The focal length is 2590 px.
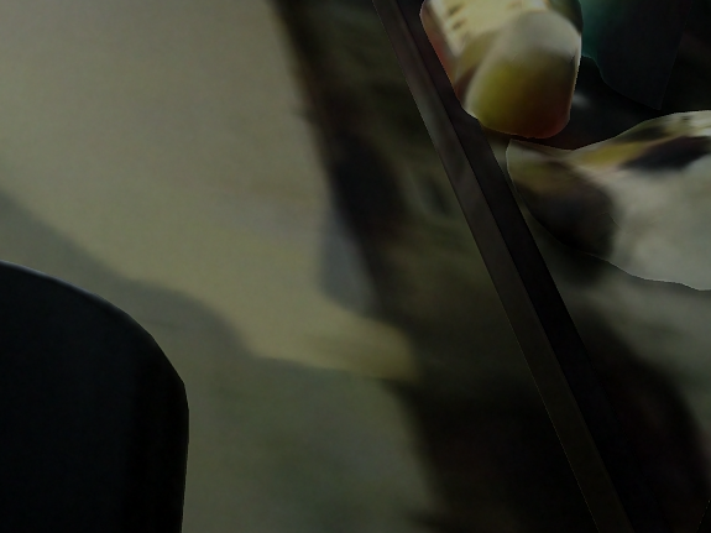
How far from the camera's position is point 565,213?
1.512 meters

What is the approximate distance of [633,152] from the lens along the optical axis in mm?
1559

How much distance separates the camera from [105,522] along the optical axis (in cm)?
78.2

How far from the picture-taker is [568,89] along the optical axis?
166.1 centimetres

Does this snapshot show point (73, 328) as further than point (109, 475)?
Yes

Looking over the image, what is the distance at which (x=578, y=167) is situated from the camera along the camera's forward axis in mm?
1580

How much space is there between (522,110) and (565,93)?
0.042 meters

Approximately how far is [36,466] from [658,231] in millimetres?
738

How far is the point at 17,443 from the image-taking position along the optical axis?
0.808 metres

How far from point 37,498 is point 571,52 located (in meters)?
0.929

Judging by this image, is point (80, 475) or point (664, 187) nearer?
point (80, 475)

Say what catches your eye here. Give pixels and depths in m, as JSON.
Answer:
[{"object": "pale bag", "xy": [676, 210], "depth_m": 1.483}]

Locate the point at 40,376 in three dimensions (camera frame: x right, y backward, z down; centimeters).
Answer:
(-10.3, -85.0, 3.6)

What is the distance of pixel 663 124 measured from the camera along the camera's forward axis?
5.239 feet

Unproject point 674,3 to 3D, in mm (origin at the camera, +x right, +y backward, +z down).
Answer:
(213, -1732, -176)

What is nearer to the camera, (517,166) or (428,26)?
(517,166)

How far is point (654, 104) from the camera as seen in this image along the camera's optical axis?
1768 millimetres
